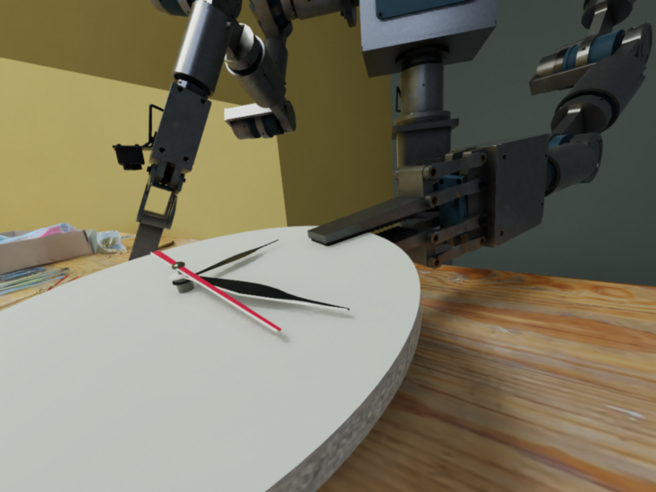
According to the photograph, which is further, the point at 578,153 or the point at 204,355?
the point at 578,153

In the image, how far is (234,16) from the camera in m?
0.347

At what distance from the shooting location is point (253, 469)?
0.154ft

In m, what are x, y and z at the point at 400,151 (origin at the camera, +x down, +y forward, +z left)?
(-0.231, 0.677, -0.178)

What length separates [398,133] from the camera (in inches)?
26.40

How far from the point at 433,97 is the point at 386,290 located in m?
0.695

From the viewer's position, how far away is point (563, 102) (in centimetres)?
40.0

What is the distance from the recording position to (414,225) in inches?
8.21

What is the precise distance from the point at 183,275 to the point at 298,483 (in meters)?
0.099

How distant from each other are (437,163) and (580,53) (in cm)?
54.2

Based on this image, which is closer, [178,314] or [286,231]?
[178,314]

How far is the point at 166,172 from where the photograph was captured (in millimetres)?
309

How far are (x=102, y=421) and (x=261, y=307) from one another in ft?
0.162

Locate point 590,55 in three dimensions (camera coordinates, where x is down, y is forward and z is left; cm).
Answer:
(-32.1, 46.6, -44.3)

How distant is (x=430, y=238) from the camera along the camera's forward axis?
0.625 feet

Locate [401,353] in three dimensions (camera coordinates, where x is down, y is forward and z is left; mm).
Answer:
(27, 69, -18)

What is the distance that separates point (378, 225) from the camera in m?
0.170

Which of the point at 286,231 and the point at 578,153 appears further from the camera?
the point at 578,153

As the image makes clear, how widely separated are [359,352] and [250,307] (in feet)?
0.158

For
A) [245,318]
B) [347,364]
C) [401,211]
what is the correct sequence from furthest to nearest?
[401,211]
[245,318]
[347,364]

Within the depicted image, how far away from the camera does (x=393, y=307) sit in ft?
0.284

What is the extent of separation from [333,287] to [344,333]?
30 millimetres

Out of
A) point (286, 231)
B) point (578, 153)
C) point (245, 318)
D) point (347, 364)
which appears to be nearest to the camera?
point (347, 364)
